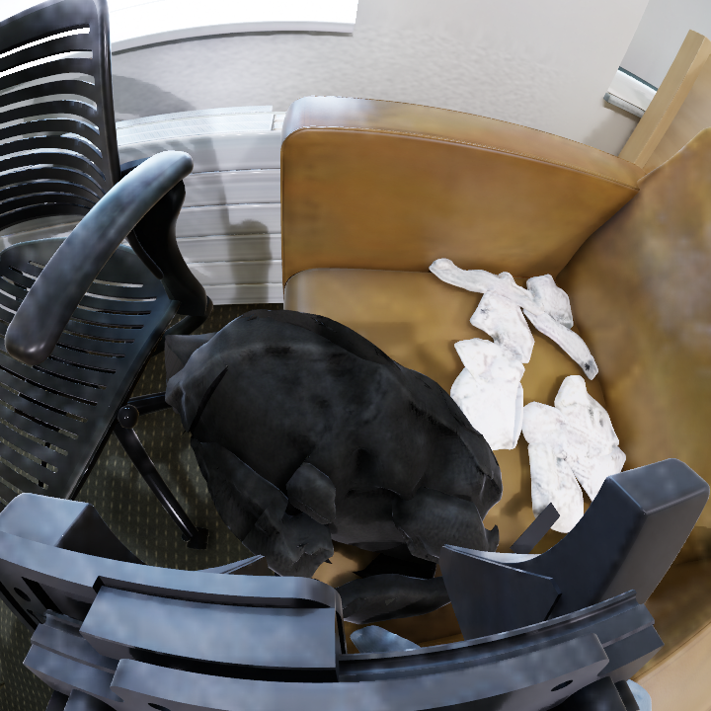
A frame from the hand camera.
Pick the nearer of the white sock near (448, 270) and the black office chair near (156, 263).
The black office chair
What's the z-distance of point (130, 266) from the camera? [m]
About 0.52 m
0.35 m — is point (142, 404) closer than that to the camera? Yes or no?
No
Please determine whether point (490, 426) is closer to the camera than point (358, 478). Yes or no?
No
